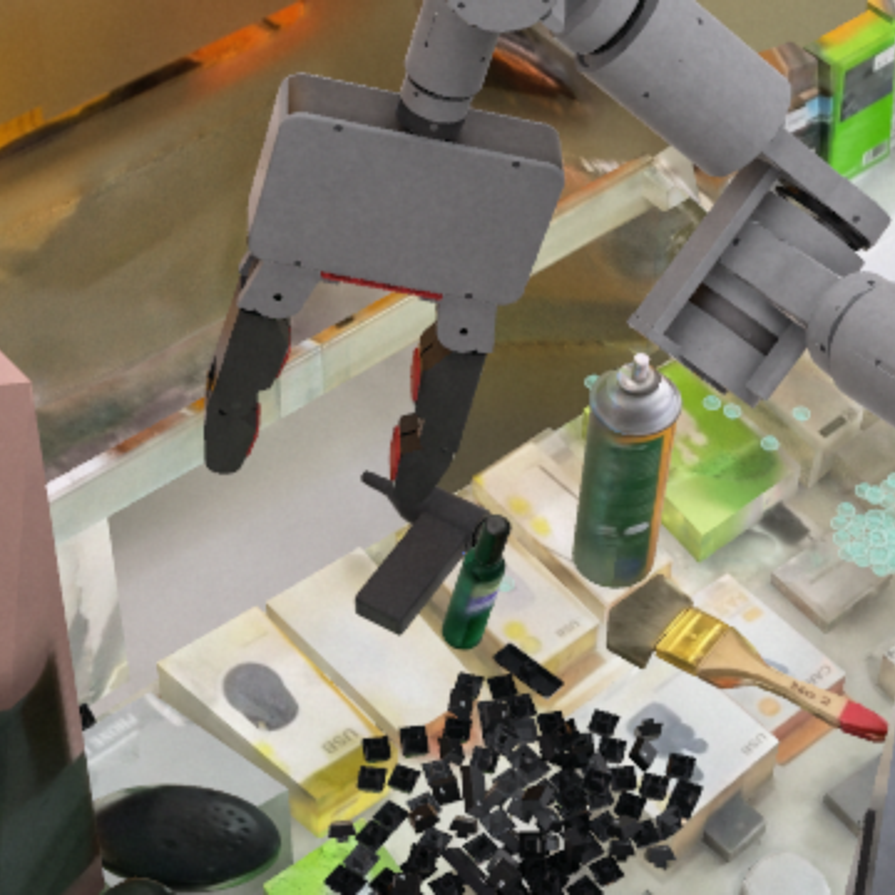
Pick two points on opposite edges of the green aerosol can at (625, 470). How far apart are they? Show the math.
True size: about 5.9 cm
Opposite edges: (582, 466), (668, 475)
Size in pixels = sqrt((668 - 582)^2 + (475 - 466)^2) = 86 px
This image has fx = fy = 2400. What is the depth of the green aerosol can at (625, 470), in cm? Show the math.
Distance = focal length * true size / size in pixels = 2400 * 5.9 / 86 = 164.7 cm
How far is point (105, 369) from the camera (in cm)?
275.5
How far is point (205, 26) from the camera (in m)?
2.539
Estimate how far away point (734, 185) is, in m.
1.427
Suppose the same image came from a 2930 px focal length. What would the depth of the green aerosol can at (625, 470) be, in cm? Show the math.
Distance = focal length * true size / size in pixels = 2930 * 5.9 / 86 = 201.0 cm
